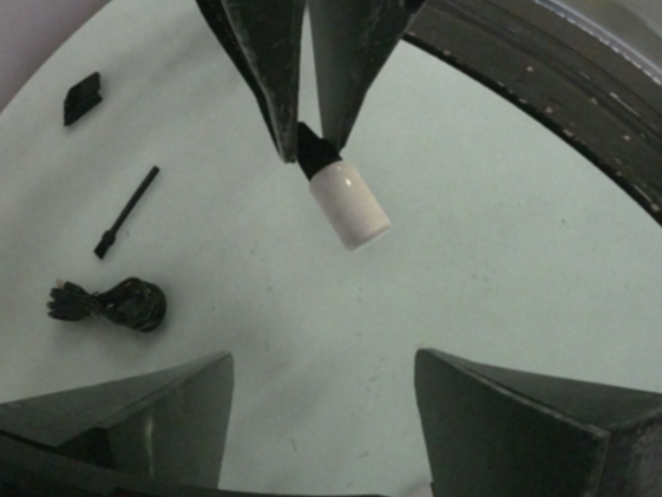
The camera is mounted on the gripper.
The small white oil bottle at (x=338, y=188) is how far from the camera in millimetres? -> Somewhere near 135 mm.
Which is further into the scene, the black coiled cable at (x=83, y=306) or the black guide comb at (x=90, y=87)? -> My answer is the black guide comb.
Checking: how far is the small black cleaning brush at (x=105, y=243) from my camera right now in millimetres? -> Roughly 242 mm from the viewpoint.
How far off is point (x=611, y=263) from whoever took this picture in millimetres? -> I'd say 179 mm.
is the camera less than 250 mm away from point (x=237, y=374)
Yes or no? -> Yes.
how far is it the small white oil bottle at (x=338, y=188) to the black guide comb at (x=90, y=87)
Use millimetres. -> Looks like 323 mm.
